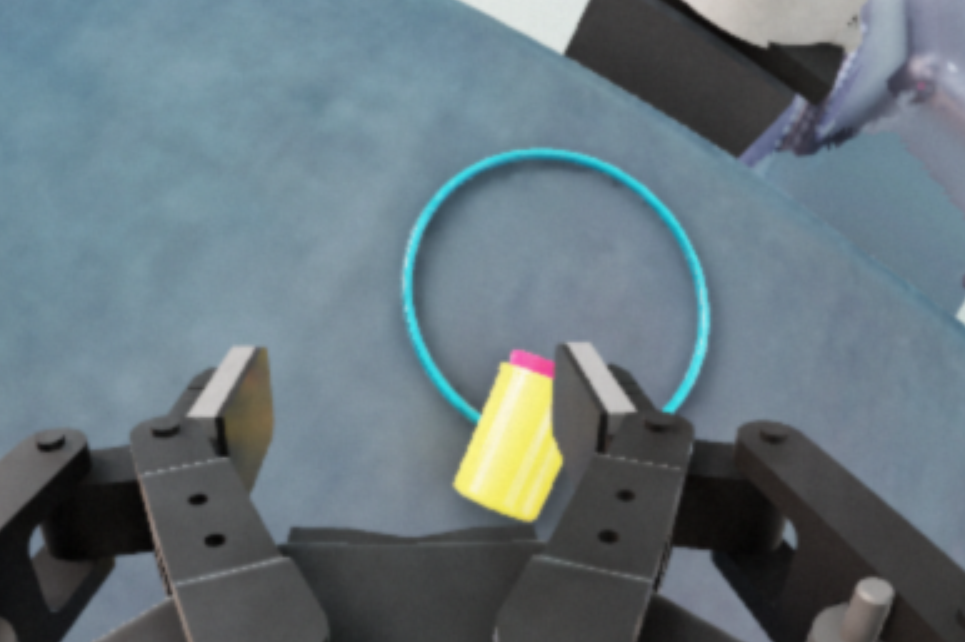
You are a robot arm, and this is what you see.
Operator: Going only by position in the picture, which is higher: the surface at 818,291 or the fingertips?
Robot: The surface at 818,291
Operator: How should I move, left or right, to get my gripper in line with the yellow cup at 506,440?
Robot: Right
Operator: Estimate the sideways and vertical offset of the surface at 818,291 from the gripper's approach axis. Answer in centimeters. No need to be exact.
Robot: 21 centimeters to the right and 3 centimeters down
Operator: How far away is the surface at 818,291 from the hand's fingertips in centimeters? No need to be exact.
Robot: 28 centimeters
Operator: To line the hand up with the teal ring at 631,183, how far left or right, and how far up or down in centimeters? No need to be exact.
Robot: 11 centimeters to the right and 2 centimeters up
